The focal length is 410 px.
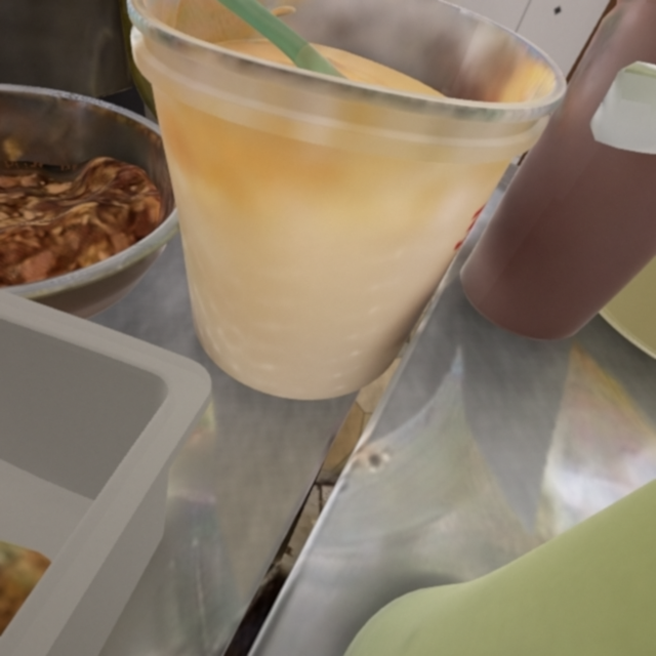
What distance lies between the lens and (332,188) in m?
0.137

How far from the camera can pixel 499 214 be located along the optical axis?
7.71 inches

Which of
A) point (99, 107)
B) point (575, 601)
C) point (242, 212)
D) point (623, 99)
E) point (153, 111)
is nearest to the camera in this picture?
point (575, 601)

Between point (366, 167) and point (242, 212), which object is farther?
point (242, 212)

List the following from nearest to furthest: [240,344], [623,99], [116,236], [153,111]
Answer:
[623,99]
[240,344]
[116,236]
[153,111]

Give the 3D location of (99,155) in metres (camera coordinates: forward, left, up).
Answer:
(0.306, 0.169, 0.128)

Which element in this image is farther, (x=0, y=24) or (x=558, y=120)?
(x=0, y=24)

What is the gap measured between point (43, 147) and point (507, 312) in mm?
337

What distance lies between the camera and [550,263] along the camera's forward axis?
179 millimetres

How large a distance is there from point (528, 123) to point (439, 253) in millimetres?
58

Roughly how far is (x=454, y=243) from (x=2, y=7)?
0.354 meters

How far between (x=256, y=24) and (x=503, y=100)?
5.08 inches

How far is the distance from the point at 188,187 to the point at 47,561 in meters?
0.152

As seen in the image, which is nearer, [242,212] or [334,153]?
[334,153]

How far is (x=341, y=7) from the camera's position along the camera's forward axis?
9.46 inches

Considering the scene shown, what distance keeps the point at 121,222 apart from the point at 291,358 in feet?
0.450

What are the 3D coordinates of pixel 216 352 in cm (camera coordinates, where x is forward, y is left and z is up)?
(24.1, 6.5, -1.4)

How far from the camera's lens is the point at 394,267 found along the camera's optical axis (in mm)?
171

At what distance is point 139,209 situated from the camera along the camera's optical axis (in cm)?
25.3

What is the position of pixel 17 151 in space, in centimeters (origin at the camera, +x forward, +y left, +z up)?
(29.7, 22.4, 12.8)

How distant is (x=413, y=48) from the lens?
24.9cm

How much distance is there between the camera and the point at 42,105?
288 millimetres

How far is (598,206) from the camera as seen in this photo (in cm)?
15.8
